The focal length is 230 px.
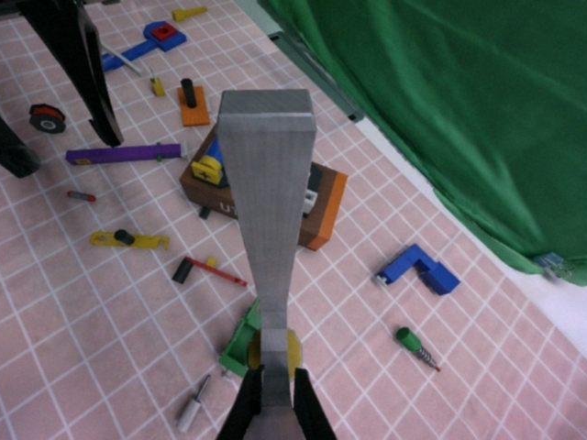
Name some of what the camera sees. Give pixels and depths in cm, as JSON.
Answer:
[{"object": "long purple bar", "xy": [83, 154], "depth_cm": 31.1}, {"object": "lever", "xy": [184, 266], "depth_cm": 28.9}, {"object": "orange board", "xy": [194, 114], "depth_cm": 39.1}, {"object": "coil", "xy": [42, 112], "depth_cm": 30.2}, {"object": "screw", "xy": [402, 335], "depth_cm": 32.1}]

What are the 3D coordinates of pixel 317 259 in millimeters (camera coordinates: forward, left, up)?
(350, -33, -60)

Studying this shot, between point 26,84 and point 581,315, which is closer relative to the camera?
point 26,84

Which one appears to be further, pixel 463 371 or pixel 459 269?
pixel 459 269

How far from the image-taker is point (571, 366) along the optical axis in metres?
0.376

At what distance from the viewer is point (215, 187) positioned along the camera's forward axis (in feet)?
0.924

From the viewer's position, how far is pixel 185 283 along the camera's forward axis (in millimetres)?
296

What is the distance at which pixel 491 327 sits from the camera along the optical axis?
37.2cm

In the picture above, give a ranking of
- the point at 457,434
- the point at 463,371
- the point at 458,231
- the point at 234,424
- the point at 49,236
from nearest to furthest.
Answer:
the point at 234,424 < the point at 49,236 < the point at 457,434 < the point at 463,371 < the point at 458,231

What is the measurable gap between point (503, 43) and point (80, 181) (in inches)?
23.91

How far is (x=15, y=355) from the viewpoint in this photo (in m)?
0.228

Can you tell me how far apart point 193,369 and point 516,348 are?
1.497 ft

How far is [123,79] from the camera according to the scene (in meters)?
0.394

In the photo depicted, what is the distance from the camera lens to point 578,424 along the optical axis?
13.39 inches

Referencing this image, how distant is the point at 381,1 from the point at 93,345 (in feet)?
2.114

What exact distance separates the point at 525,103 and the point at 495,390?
0.387 meters

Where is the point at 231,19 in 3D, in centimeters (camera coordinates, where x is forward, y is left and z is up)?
(51.9, 14.9, 46.4)

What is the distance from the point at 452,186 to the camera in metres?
0.443
